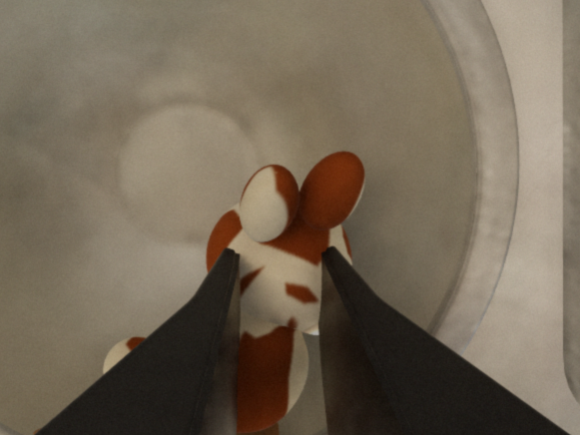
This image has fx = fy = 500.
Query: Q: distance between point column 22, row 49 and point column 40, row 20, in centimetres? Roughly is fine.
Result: 1 centimetre.
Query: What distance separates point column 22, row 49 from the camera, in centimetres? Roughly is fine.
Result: 14 centimetres.
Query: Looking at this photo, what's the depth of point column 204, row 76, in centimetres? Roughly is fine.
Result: 16 centimetres.
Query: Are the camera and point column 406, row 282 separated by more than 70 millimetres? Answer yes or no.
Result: Yes.
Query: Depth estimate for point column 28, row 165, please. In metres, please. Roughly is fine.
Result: 0.15 metres.
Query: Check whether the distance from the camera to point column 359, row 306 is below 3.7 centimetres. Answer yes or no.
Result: No.
